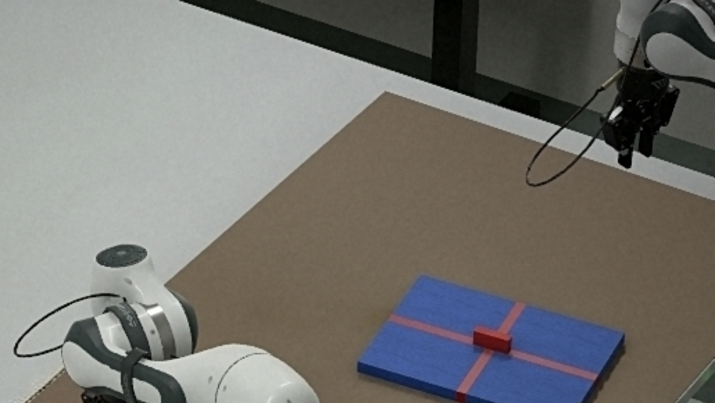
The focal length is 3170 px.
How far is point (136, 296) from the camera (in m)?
4.170
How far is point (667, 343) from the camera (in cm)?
470.4
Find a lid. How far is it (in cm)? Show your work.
Pixel: (443, 352)
Edge pixels: (385, 321), (598, 384)
Size in pixels = √((598 - 385)² + (384 - 321)²) = 222 px
Real size ≈ 33.7 cm
Depth = focal length × real size / size in pixels = 3170 × 33.7 / 222 = 481.2 cm
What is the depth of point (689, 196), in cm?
498.7
